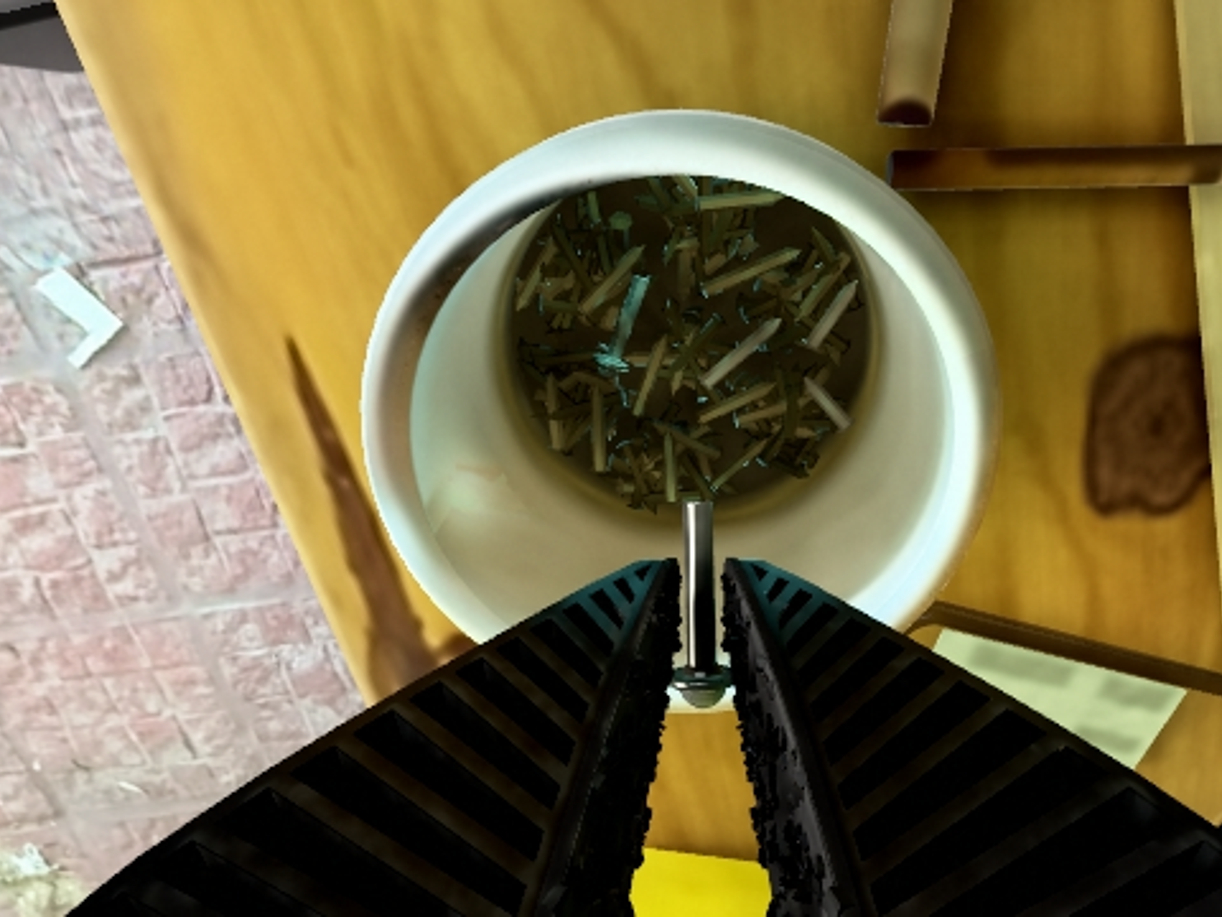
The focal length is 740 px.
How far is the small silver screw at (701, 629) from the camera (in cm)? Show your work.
Physical size ~ 2.2 cm
Endpoints: (701, 502), (701, 707)
Size in pixels = 707 - 502 = 205 px
Distance = focal length * physical size / size in pixels = 740 * 2.2 / 205 = 7.9 cm
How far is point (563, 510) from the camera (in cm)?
16.7
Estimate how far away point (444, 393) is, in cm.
12.6
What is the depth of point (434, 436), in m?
0.120
